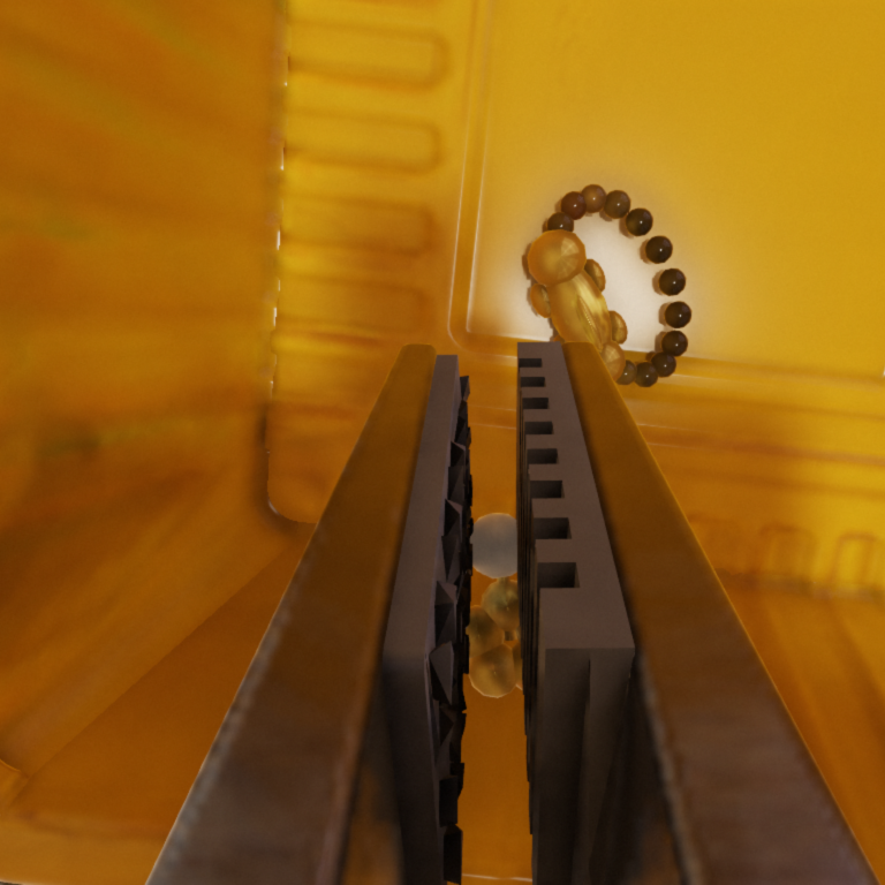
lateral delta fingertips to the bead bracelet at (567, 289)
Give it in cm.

1.3 centimetres right.

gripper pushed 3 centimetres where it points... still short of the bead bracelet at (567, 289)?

Yes.

